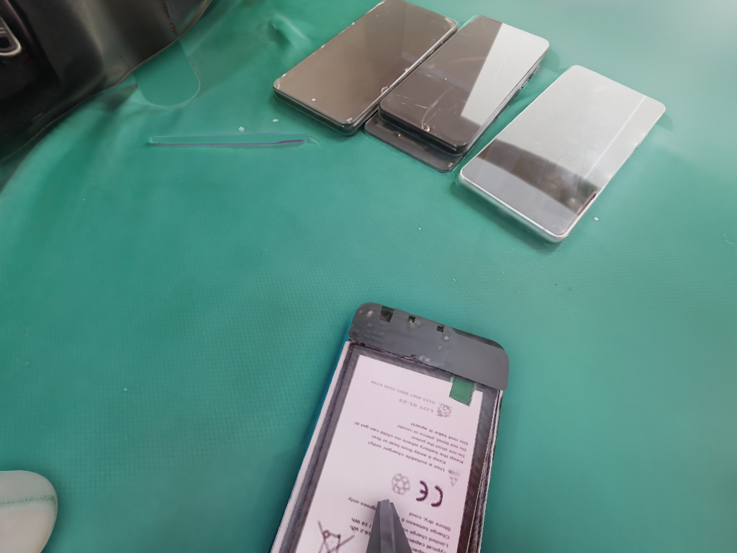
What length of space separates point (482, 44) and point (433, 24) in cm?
4.7

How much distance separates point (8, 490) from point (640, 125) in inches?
15.44

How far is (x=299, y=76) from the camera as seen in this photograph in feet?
0.836

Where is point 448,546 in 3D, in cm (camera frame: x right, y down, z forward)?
(2.9, 9.8, 12.1)

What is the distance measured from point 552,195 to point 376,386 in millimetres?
160

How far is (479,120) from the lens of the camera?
0.773 feet

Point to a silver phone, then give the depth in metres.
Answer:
(587, 120), 0.237 metres

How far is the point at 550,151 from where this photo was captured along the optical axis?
0.734ft

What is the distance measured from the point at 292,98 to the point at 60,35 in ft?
0.458

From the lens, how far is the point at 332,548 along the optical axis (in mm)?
121

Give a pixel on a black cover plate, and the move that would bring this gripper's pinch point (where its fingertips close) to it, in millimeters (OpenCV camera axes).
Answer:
[435,343], offset (24, -55, 22)

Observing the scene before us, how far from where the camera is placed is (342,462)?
0.133 m

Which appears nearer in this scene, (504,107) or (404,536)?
(404,536)

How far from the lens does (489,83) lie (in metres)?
0.254

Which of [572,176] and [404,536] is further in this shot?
[572,176]

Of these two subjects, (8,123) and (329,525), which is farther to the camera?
(8,123)

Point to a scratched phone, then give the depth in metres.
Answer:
(458,83), 0.253 metres

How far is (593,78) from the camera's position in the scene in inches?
10.18

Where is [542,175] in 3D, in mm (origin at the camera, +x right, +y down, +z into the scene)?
(111, -65, 214)

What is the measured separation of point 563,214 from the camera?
20.1cm
